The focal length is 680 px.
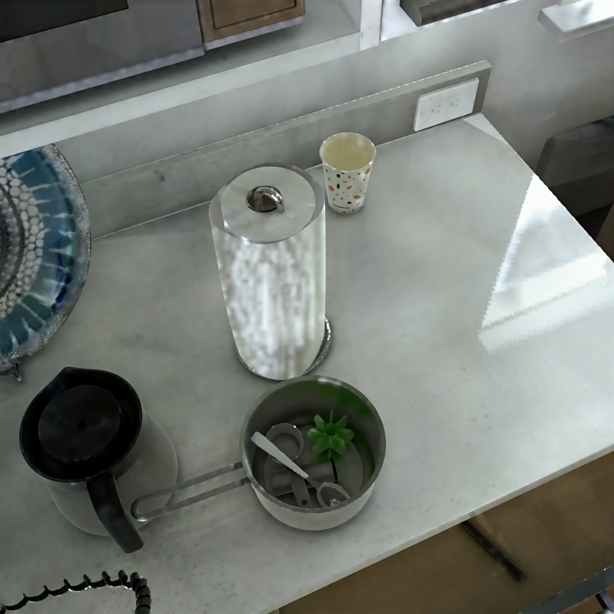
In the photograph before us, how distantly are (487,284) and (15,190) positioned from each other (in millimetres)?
689

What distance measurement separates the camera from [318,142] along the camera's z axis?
1.152 meters

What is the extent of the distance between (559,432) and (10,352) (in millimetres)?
771

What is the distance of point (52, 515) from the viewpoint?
2.832 ft

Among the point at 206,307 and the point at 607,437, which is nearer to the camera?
the point at 607,437

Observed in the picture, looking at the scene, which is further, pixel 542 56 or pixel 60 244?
pixel 542 56

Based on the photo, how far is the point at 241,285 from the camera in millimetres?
808

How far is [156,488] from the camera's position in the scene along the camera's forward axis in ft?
2.667

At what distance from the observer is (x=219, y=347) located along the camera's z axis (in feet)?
3.266

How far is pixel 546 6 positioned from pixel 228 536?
39.09 inches

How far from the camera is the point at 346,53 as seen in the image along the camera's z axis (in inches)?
22.53

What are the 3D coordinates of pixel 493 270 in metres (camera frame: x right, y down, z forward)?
(0.291, -0.057, 1.063)

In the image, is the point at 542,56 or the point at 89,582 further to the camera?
the point at 542,56

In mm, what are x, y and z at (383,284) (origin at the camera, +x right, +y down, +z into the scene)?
(118, -35, 1052)

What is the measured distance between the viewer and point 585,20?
3.749 ft

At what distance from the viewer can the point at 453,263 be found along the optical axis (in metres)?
1.072

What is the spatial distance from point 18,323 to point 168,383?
23.1 cm
